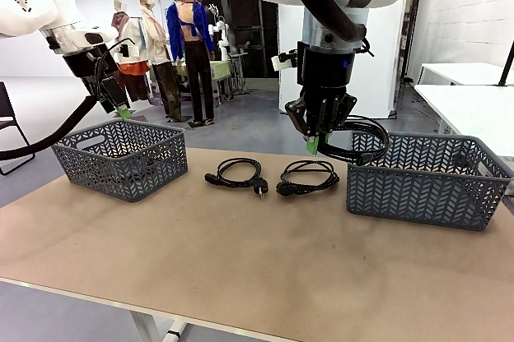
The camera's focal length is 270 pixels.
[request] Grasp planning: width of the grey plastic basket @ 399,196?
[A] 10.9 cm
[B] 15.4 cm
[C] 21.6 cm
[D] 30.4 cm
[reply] D
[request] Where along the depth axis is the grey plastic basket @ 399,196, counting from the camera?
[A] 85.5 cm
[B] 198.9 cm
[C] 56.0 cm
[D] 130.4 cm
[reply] C
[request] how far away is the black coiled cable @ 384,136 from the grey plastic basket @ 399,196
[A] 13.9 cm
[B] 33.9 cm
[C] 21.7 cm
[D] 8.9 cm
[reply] A
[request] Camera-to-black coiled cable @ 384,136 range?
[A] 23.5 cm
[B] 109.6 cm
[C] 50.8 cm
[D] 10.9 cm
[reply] C
